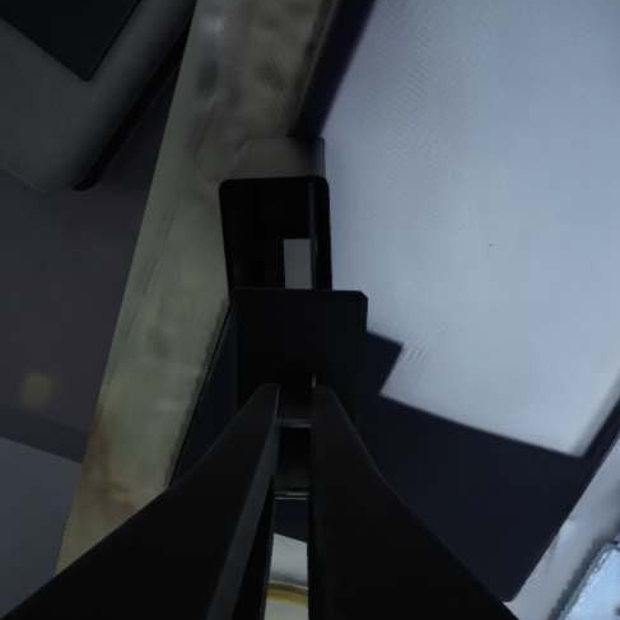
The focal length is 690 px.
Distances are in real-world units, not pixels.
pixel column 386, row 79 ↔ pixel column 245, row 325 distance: 3.8 in.
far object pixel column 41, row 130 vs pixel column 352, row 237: Pixel column 41, row 130.
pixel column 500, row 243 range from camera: 7.8 in.
